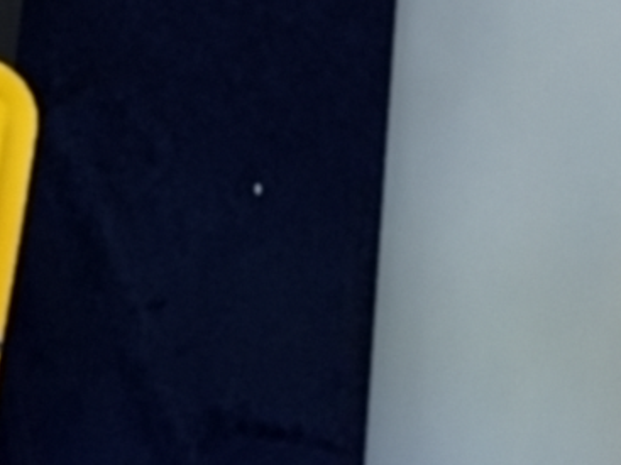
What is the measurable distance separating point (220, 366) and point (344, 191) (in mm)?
155

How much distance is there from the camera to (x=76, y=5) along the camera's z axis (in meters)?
0.618

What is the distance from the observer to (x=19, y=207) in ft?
1.524

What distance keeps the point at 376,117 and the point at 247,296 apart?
17.2cm

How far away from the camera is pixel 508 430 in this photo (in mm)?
672

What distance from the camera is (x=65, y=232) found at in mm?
595

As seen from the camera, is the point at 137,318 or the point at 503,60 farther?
the point at 503,60

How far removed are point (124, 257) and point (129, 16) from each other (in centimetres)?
14.6

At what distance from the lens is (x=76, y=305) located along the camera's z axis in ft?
1.950

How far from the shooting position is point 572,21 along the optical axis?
0.684 metres

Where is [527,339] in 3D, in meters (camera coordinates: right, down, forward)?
(0.136, 0.067, 0.672)

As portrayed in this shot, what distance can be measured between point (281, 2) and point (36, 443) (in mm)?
330

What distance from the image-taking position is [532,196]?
0.688 m

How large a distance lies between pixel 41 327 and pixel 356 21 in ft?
1.049

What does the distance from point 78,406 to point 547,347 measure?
285 mm

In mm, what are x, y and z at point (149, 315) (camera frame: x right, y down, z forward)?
(-95, 49, 622)

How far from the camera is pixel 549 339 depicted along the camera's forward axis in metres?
0.658

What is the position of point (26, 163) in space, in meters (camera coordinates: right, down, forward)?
(-0.126, -0.031, 0.469)

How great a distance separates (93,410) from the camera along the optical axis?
593 mm
